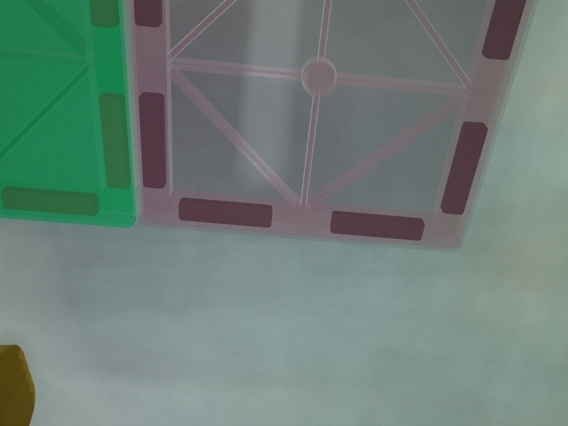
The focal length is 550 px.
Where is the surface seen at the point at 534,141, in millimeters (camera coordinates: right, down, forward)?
(54, -15, 120)

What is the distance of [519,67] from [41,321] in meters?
0.133

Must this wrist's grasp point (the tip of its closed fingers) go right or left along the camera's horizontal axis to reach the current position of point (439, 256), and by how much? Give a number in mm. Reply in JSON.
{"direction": "right", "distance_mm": 35}

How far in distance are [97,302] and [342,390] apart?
0.073 meters

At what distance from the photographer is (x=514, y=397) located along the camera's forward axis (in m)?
0.161

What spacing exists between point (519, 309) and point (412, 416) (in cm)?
4.8

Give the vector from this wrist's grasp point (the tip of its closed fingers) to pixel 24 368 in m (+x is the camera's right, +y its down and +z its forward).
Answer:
(-0.048, 0.000, 0.000)

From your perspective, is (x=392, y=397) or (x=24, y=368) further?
(x=392, y=397)

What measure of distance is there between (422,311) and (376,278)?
1.7cm

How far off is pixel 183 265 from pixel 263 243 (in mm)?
21

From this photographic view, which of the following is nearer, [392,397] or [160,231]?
[160,231]

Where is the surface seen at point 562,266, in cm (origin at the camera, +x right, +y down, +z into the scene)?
(6.9, 1.3, 13.7)

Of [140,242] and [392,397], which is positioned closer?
[140,242]

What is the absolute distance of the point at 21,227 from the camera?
13.5cm

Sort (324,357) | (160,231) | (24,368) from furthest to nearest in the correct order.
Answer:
(324,357) → (160,231) → (24,368)

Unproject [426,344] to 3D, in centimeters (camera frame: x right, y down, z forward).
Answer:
(3.9, 3.6, 15.1)

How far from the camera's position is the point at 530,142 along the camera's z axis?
12.0 centimetres

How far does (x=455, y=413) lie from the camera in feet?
0.542

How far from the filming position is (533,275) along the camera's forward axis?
0.138m

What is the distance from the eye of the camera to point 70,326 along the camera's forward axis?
0.151 m

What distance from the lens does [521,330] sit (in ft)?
0.485

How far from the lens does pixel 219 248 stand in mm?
136

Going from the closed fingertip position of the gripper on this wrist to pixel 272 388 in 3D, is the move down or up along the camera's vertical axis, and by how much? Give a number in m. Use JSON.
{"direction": "down", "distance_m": 0.025}

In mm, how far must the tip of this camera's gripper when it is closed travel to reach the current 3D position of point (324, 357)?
61

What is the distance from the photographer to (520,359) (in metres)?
0.153

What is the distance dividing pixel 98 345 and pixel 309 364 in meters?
0.059

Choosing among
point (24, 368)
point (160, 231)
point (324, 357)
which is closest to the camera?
point (24, 368)
